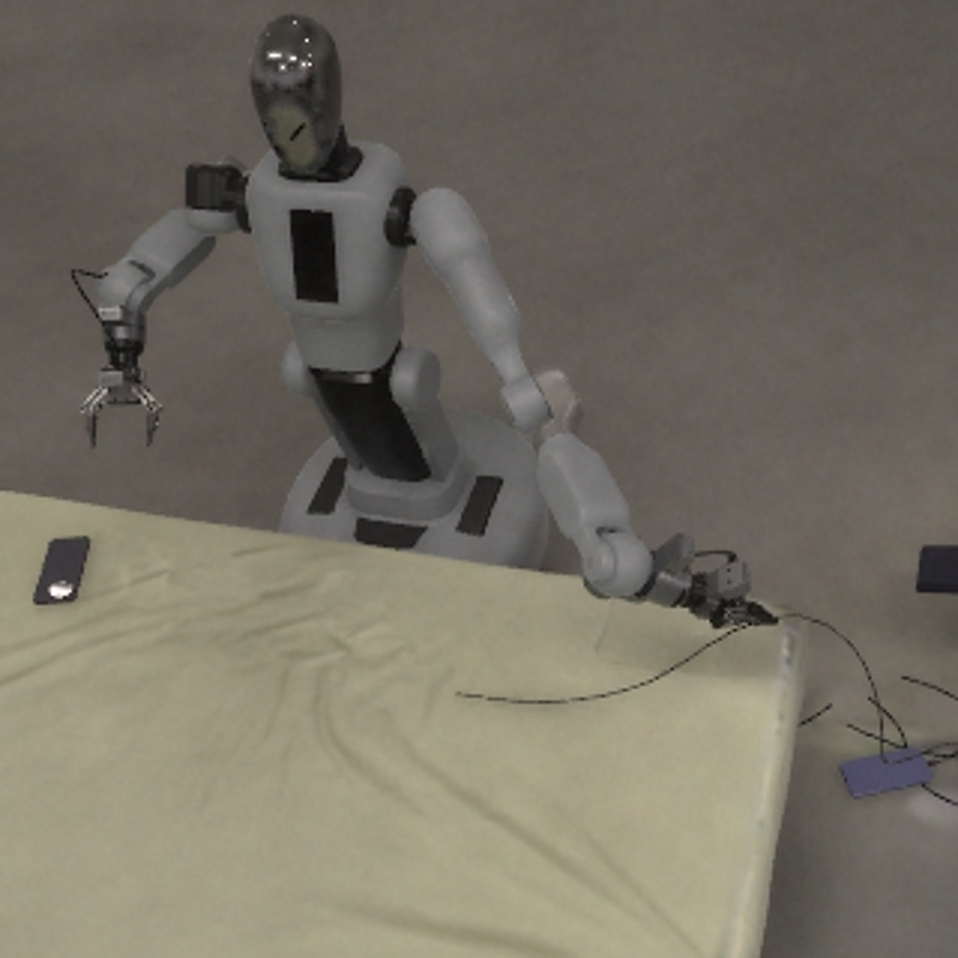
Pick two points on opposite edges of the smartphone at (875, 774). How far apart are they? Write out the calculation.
Physical size ≈ 16.9 cm
Edges: (844, 781), (927, 763)
Size in the image = √((927 − 844)² + (781 − 763)²) = 85 px
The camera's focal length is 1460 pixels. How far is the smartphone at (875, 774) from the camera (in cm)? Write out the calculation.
Depth = focal length × physical size / size in the image = 1460 × 16.9 / 85 = 290.3 cm
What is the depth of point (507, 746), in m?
2.384
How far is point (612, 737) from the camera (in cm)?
238.2
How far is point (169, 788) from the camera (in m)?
2.367
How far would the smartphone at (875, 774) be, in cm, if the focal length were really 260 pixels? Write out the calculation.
Depth = focal length × physical size / size in the image = 260 × 16.9 / 85 = 51.7 cm
